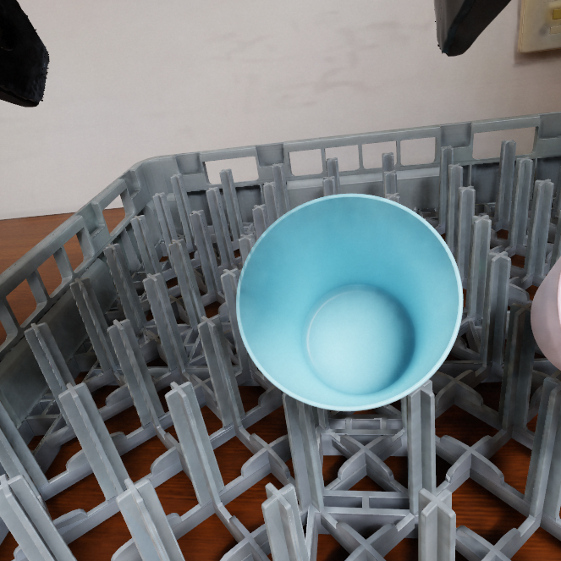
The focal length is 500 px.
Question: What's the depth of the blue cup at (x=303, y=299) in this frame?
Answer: 23.9 centimetres

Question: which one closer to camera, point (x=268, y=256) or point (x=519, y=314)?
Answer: point (x=268, y=256)

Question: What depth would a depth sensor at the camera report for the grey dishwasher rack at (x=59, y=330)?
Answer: 38.2 centimetres

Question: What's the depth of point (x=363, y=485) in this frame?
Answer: 27.8 centimetres

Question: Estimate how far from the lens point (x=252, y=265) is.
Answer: 18.6 centimetres

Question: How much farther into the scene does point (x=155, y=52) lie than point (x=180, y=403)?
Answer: 40.8 centimetres

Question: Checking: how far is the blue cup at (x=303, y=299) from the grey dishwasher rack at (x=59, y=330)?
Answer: 23.2 centimetres

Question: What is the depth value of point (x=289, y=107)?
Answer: 65.1 centimetres

